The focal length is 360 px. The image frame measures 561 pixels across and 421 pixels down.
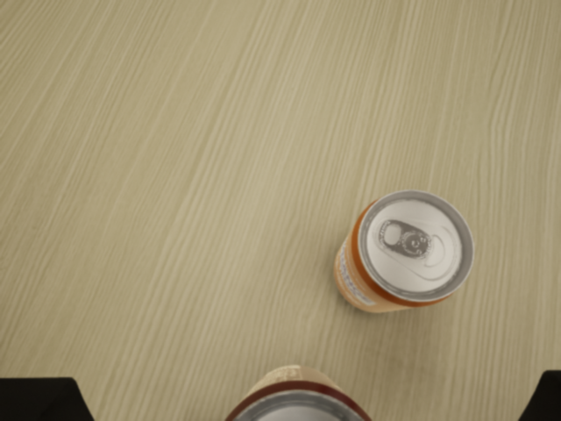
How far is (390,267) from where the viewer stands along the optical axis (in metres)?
0.17

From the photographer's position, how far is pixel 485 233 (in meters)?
0.28

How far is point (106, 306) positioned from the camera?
0.27 m

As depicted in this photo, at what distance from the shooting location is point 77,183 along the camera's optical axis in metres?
0.30

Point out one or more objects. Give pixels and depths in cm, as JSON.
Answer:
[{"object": "orange soda can", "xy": [408, 245], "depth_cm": 17.2}]

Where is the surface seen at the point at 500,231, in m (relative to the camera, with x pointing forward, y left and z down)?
(0.277, -0.168, 0.016)

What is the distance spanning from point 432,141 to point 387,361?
17.7 centimetres

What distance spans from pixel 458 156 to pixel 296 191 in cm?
13.5

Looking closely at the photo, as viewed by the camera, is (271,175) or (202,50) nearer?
(271,175)

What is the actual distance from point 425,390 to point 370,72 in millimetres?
257

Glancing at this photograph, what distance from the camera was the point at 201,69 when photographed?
0.33 meters

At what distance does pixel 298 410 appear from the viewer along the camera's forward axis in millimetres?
108

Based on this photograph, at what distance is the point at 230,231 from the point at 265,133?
0.294 ft

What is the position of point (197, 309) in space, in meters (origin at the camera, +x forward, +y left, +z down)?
(0.268, 0.061, 0.073)

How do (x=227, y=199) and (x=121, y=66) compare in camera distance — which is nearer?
(x=227, y=199)

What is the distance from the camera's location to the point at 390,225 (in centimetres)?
17.7

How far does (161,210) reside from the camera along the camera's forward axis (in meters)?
0.29

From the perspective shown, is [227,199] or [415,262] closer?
[415,262]
